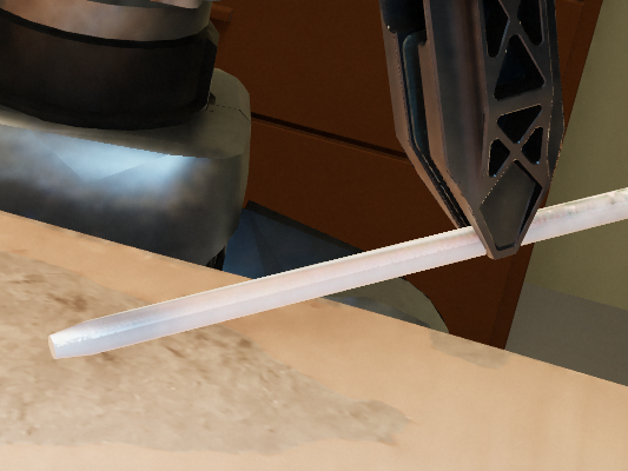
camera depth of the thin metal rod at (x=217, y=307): 13.4 inches.
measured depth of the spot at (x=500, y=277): 81.7 inches.
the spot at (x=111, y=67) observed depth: 22.4 inches.
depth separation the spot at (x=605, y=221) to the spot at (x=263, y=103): 66.5 inches.
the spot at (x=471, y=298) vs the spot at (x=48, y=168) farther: The spot at (x=471, y=298).
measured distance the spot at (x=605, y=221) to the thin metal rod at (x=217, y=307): 3.7 inches.
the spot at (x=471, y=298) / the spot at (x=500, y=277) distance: 1.8 inches.
